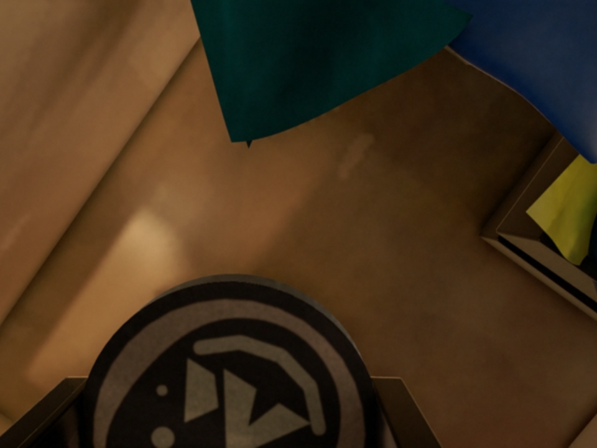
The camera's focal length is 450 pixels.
Prompt: What's the depth of the point at (255, 292) in this frame?
Response: 84 millimetres

Prompt: Answer this for the image: the point at (476, 81) closer to the camera than the point at (82, 130)? (yes/no)
Response: no

Prompt: How far is the point at (382, 371) from where the picture was taken?
Response: 145 millimetres

Prompt: Using depth, how far is the point at (392, 417) from the yellow band at (577, 198)?
Response: 57 millimetres

